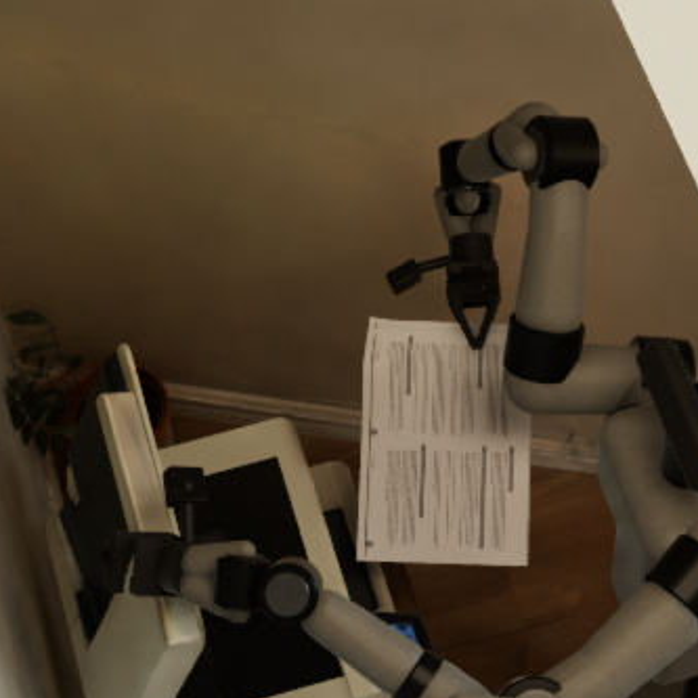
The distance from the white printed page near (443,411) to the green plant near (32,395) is 103 cm.
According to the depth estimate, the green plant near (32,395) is 366 cm from the camera.
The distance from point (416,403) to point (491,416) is 10 cm.
